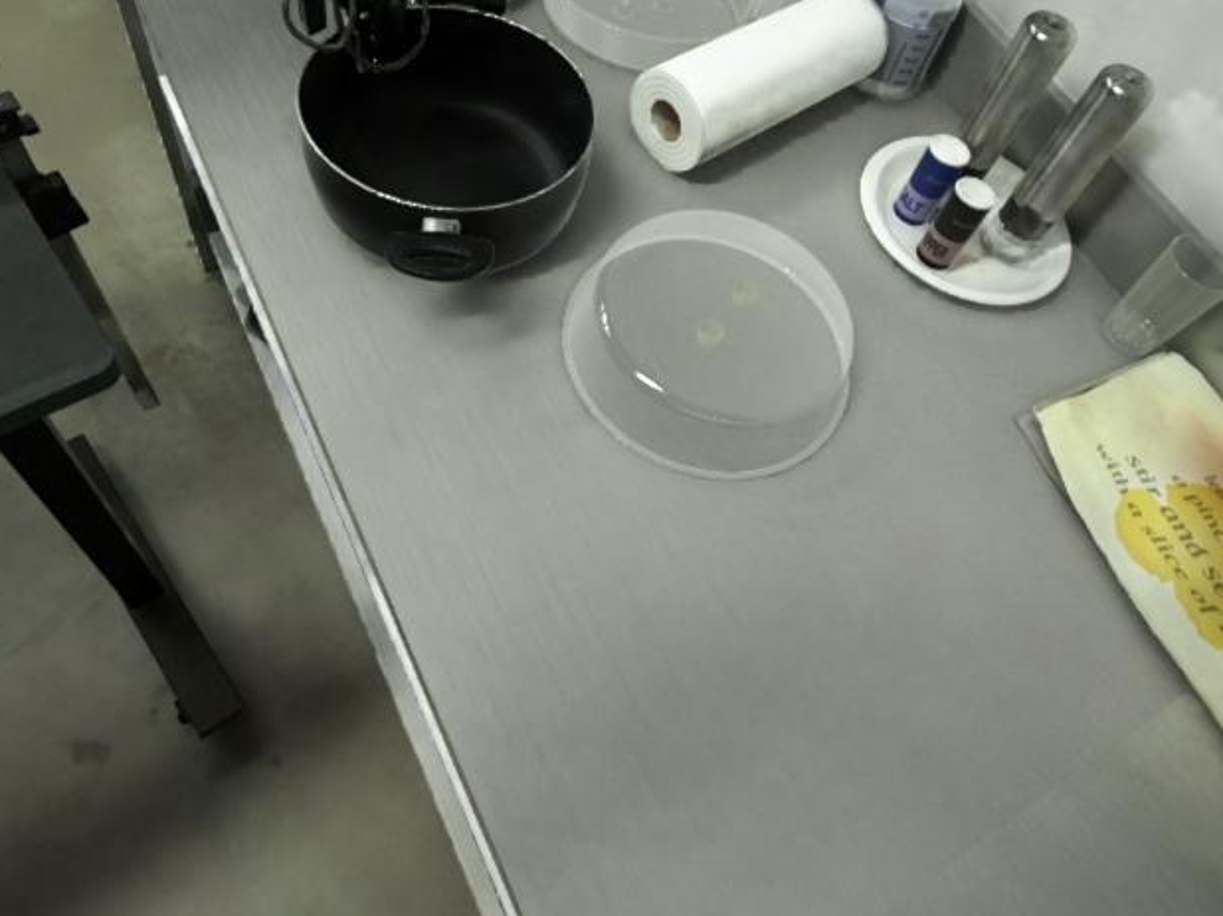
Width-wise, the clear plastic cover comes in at 24 centimeters.
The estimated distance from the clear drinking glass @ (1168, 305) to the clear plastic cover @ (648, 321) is 49 centimeters.
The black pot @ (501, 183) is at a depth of 87 centimeters.
